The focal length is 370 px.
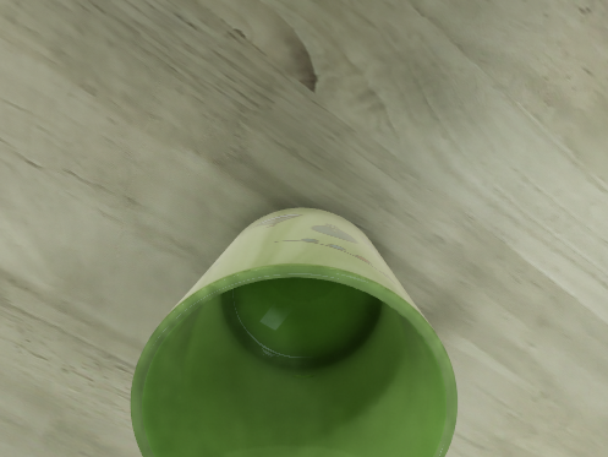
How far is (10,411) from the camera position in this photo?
0.201 metres

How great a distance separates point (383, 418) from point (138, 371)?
84mm

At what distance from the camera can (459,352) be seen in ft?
0.624

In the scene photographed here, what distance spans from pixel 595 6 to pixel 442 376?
0.171 metres

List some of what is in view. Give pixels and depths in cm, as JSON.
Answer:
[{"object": "green mug", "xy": [346, 417], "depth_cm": 13.9}]

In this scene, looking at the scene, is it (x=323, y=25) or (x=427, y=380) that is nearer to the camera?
(x=427, y=380)

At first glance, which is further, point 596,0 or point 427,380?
point 596,0

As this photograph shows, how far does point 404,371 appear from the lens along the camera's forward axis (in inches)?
4.92

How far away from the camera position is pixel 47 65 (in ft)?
0.547

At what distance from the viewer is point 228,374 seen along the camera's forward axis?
15.1 cm

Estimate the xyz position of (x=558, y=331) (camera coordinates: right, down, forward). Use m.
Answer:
(0.137, 0.056, 0.187)

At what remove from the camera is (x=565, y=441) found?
0.201 m

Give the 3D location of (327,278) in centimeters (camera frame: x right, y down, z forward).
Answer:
(0.6, 1.2, 8.3)

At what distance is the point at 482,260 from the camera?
0.591 feet

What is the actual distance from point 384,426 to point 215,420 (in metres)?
0.059

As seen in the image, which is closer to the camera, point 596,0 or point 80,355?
point 596,0

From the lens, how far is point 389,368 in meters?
0.140

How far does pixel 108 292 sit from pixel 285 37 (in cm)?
14.6
